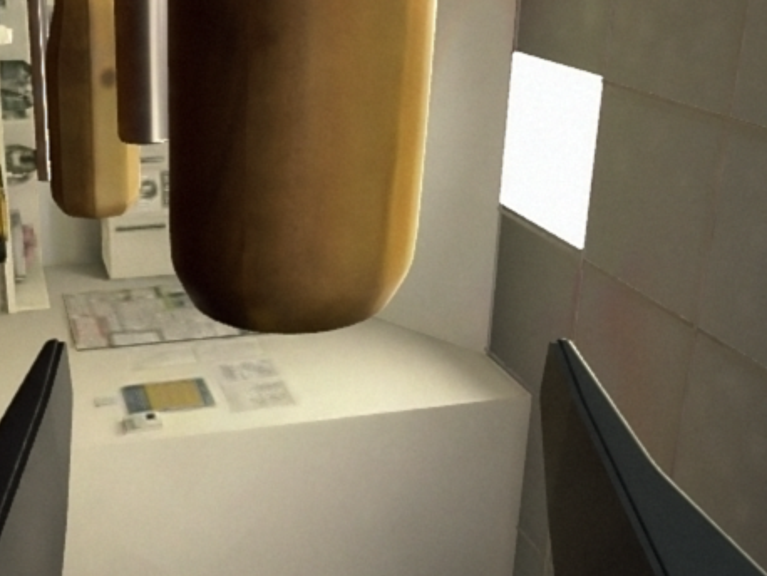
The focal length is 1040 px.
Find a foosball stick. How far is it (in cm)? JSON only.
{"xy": [344, 133], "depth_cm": 12.5}
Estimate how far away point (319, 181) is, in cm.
12.7
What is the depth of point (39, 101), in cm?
86.2
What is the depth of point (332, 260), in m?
0.131
